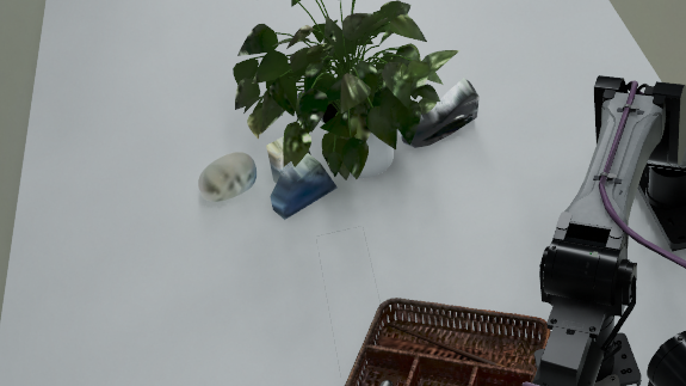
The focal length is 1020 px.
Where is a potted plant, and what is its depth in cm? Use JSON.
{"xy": [356, 130], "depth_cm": 155.3}
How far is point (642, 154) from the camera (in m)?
1.038
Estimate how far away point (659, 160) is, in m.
1.137
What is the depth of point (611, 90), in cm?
107.6
